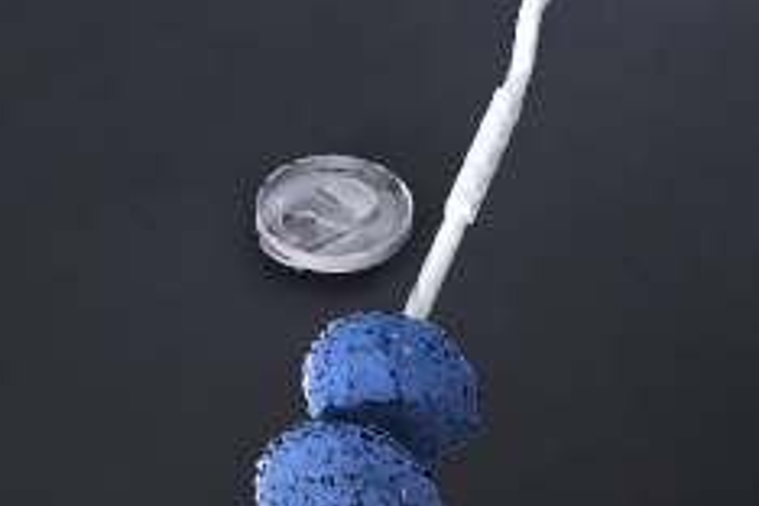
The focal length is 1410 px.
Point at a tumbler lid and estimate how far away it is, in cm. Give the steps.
Pixel: (316, 218)
Endpoints: (257, 214), (411, 214)
Size in pixels = 411 - 257 = 154 px
Real size ~ 8.7 cm
Depth = focal length * real size / size in pixels = 1410 * 8.7 / 154 = 79.7 cm
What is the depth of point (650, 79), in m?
0.865
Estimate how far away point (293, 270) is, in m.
0.766
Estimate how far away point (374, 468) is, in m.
0.438
